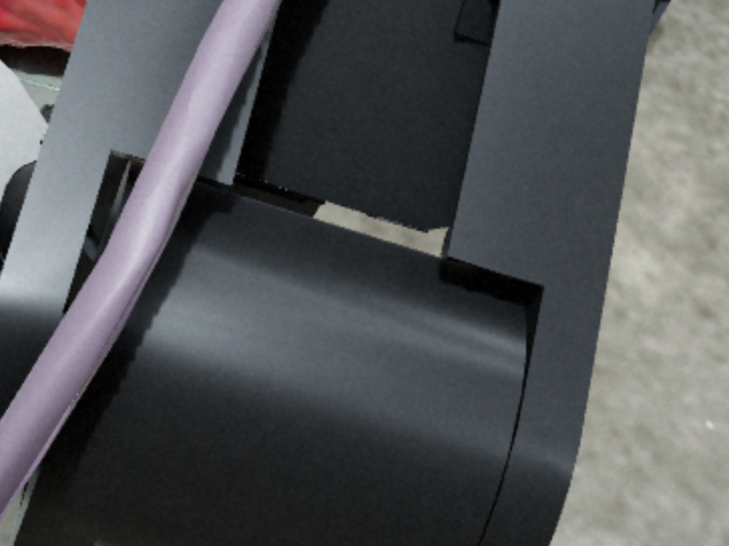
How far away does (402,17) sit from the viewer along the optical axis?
0.301 metres

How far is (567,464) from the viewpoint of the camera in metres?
0.249

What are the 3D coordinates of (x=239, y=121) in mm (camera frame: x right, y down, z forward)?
(-19, -23, 252)

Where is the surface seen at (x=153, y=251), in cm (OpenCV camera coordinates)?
(-2.9, -0.3, 22.4)

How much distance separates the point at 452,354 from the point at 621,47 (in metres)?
0.063

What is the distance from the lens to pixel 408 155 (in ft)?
0.997

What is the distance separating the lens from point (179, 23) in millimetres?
255

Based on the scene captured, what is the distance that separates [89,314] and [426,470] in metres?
0.057

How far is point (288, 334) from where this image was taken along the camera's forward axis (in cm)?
24.3

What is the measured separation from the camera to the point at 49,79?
32.72 inches

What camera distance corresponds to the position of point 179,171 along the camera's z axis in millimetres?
227

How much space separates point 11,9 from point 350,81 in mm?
508

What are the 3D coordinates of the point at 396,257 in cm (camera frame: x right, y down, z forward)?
(0.5, -0.2, 26.2)

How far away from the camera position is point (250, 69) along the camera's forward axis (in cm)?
25.6

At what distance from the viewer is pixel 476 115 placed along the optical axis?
10.41 inches
